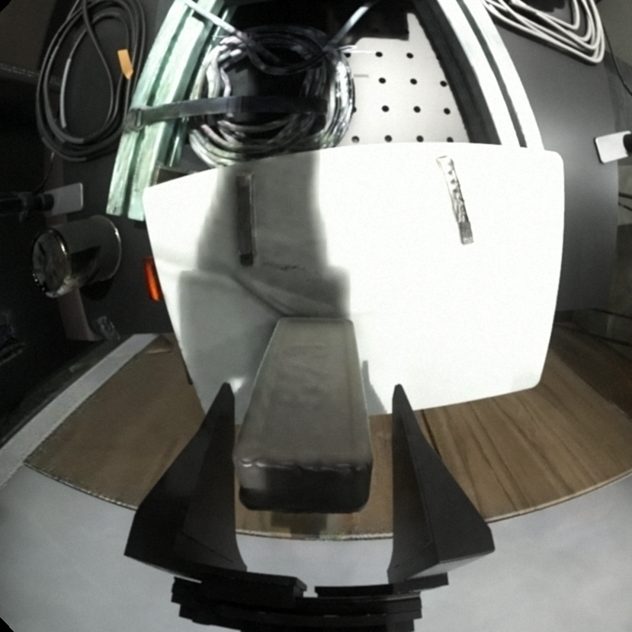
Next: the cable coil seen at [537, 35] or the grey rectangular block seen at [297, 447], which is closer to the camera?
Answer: The grey rectangular block
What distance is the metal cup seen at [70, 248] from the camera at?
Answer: 0.188 m
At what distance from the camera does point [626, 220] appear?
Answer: 0.725 m
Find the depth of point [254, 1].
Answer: 0.135 m
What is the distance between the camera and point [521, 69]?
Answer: 0.175 m
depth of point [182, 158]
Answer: 0.216 m
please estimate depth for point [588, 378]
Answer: 0.695 m
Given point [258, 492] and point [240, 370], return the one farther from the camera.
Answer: Point [240, 370]
